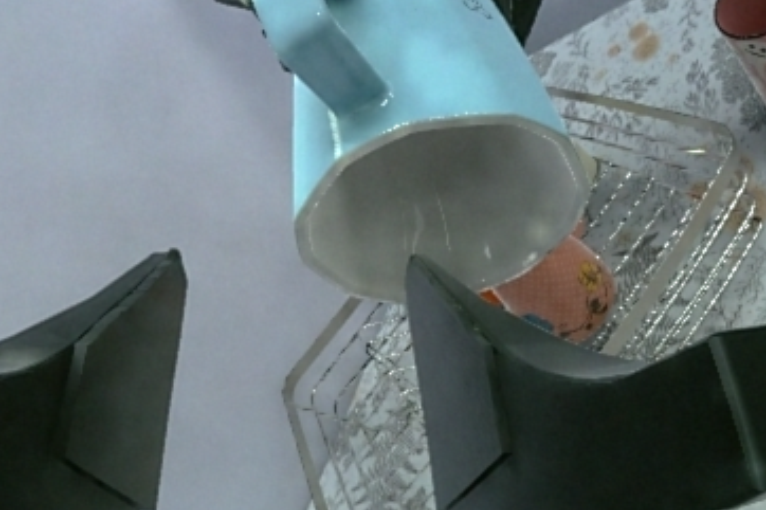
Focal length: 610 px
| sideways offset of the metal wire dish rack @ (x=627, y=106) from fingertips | 25 centimeters right |
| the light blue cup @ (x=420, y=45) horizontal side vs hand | right |
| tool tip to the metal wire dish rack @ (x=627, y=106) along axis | 23 centimeters |
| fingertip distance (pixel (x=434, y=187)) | 9 centimeters |
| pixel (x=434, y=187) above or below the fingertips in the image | above |
